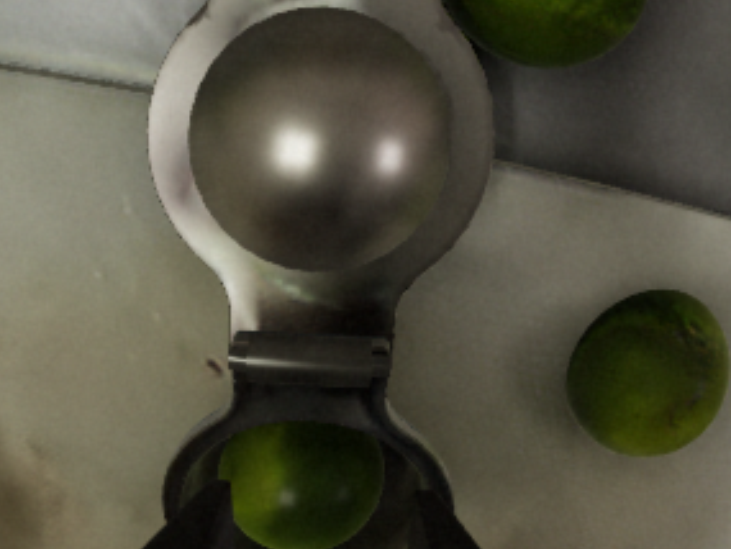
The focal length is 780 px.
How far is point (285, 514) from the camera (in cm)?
17.1
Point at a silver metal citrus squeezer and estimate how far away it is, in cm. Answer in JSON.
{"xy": [383, 121], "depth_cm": 12.7}
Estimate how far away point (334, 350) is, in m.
0.15
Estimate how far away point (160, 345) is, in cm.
19.0
